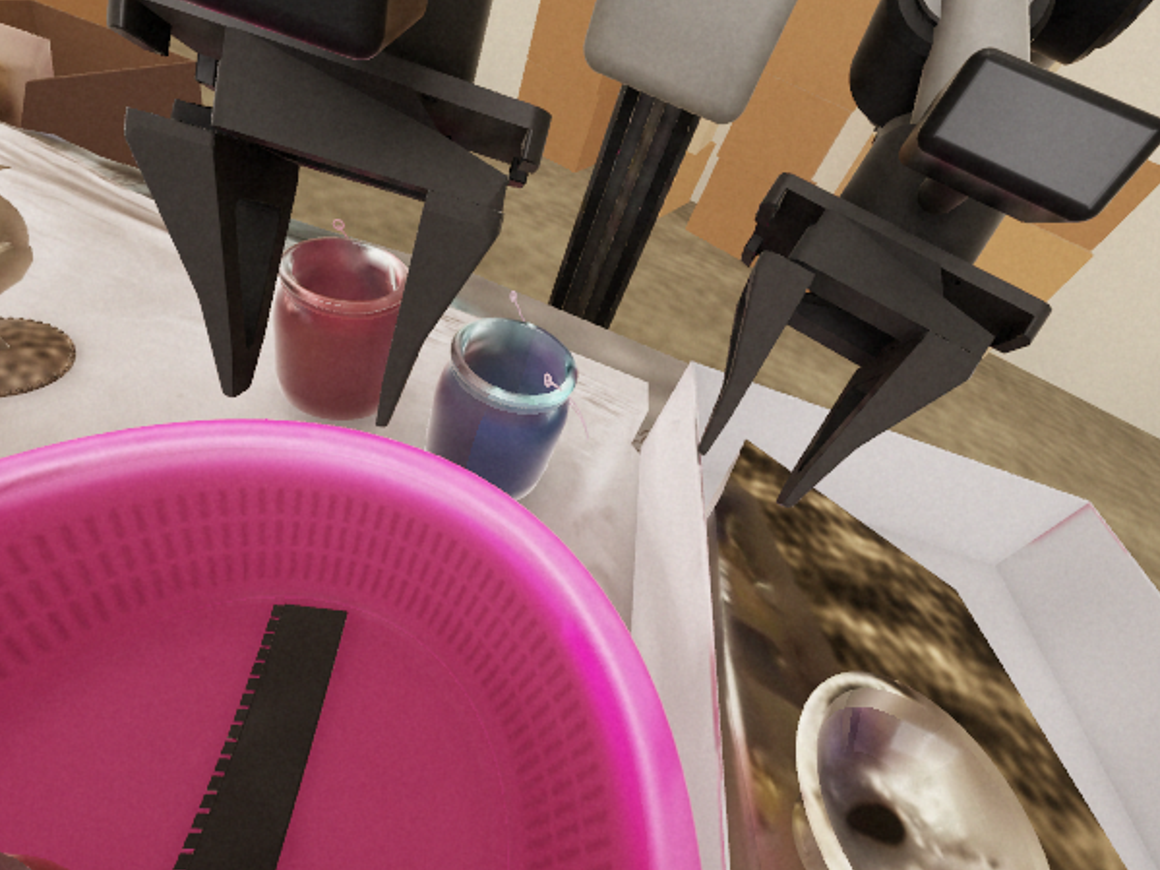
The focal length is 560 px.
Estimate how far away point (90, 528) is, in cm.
22.2
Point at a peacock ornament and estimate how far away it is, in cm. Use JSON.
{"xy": [26, 353], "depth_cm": 32.8}
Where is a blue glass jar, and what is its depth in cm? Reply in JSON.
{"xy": [500, 423], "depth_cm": 31.2}
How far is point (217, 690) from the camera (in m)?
0.244
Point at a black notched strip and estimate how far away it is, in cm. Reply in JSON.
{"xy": [250, 859], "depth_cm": 20.4}
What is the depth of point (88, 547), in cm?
22.4
